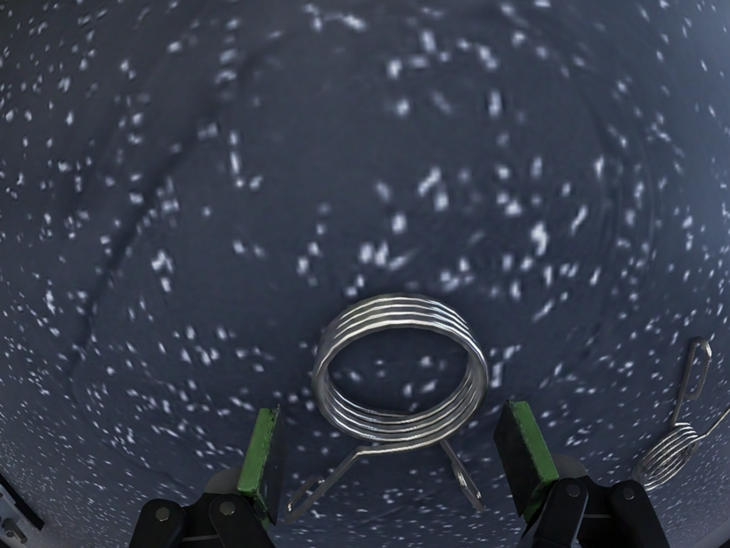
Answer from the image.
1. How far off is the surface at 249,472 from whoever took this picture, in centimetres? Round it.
Approximately 9 cm.
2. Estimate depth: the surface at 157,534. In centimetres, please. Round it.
Approximately 6 cm.
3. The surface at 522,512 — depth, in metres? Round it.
Approximately 0.09 m.
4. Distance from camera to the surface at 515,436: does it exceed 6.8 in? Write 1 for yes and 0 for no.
0
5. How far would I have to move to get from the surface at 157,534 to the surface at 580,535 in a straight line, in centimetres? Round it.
Approximately 12 cm.
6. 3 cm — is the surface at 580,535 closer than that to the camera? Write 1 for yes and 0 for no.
0
